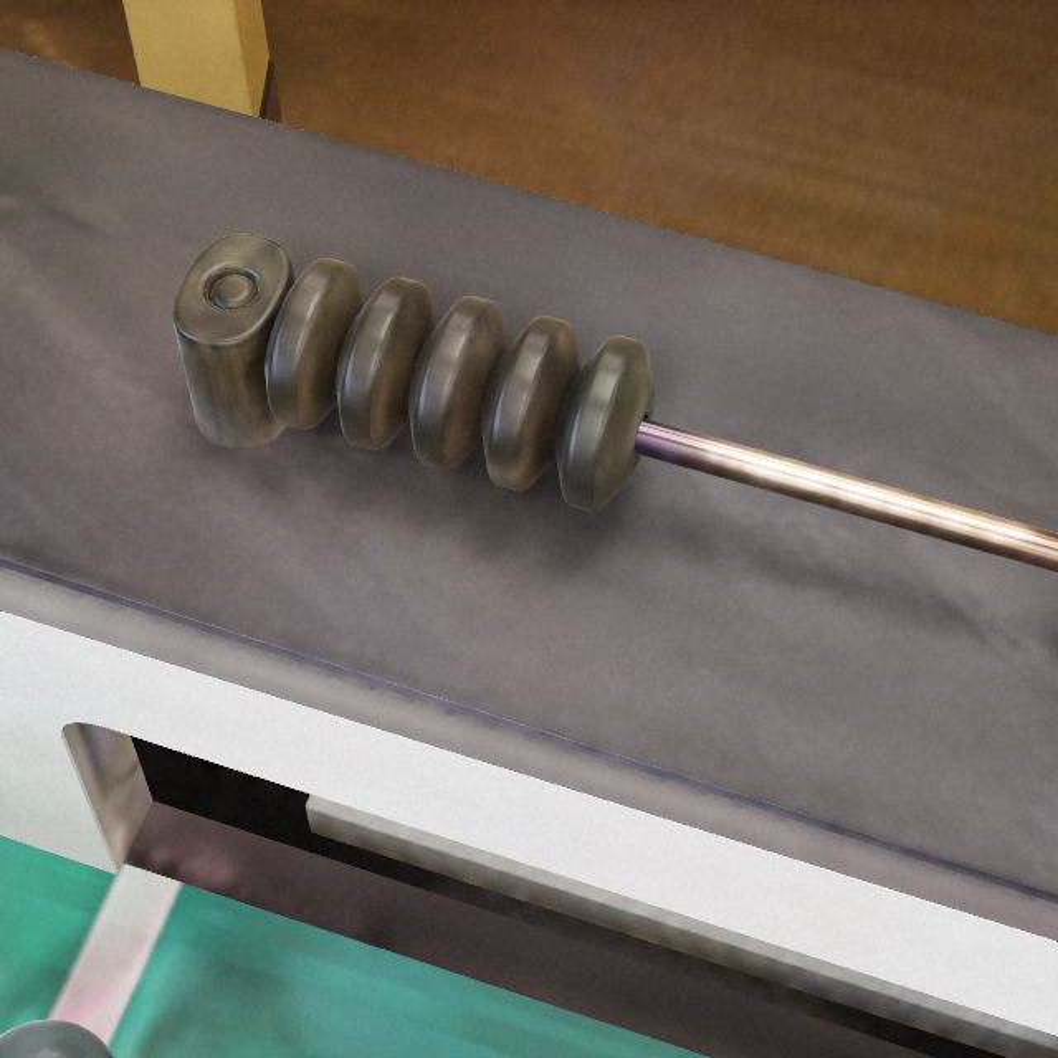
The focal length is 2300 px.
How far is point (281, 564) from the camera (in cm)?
40.8
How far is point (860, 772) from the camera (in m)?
0.385
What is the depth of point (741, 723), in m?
0.390
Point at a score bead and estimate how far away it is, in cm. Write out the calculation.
Pixel: (551, 362)
Endpoints: (502, 487), (553, 317)
Apparent span = √((553 - 502)² + (487 - 317)²) = 177 px
Actual span ≈ 3.0 cm
Distance = focal length × actual span / apparent span = 2300 × 3.0 / 177 = 39.0 cm
